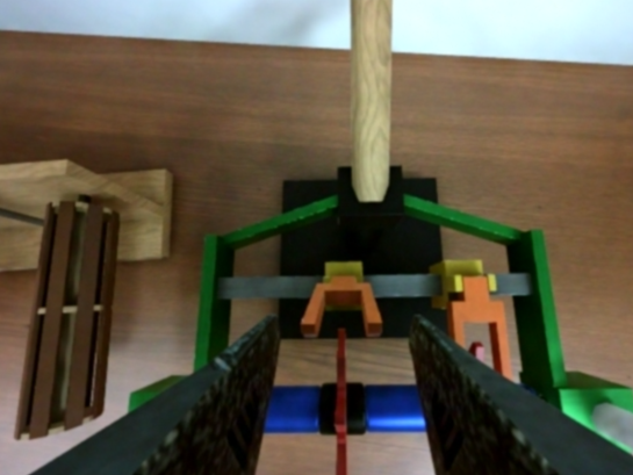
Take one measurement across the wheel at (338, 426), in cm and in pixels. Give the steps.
True size ≈ 2.3 cm
Opposite edges: (318, 426), (365, 426)
Apparent size = 365 - 318 = 47 px
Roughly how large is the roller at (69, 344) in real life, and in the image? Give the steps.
True size ≈ 17.2 cm
Opposite edges: (57, 433), (89, 203)
Apparent size = sqrt((89 - 57)^2 + (433 - 203)^2) = 232 px
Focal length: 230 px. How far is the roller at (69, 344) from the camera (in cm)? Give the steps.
Distance = focal length * true size / apparent size = 230 * 17.2 / 232 = 17.1 cm
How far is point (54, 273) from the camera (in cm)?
17.6
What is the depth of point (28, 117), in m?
0.303
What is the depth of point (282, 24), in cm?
29.3
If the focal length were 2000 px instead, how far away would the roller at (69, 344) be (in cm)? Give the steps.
Distance = focal length * true size / apparent size = 2000 * 17.2 / 232 = 148.3 cm
